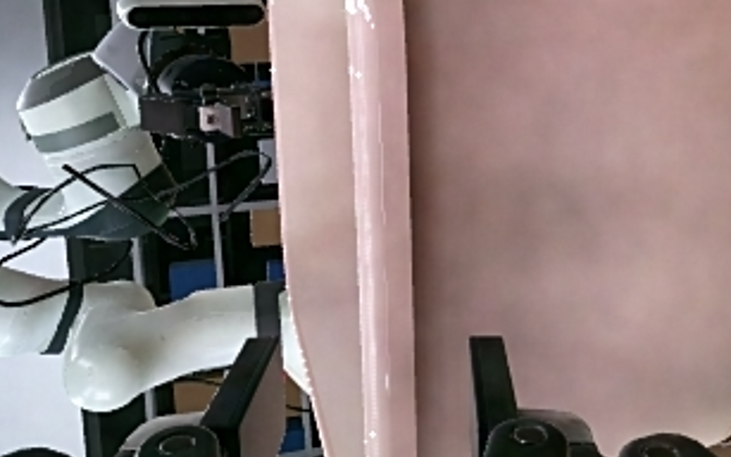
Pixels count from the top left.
Of the two, the point at <425, 139> and the point at <146, 115>, the one nearest the camera is the point at <425, 139>.
Of the two, the point at <58, 341> and the point at <701, 67>, the one nearest the camera is the point at <701, 67>.
Of the two, the point at <186, 15> and the pink bin at pixel <422, 46>, the one nearest the camera is the pink bin at pixel <422, 46>.
Of the two, the point at <322, 320> and the point at <489, 312>, the one nearest the camera is the point at <489, 312>.
The point at <322, 320> and the pink bin at pixel <422, 46> are 0.290m apart.
The distance from the point at <701, 67> to the point at <186, 15> is 0.511m.
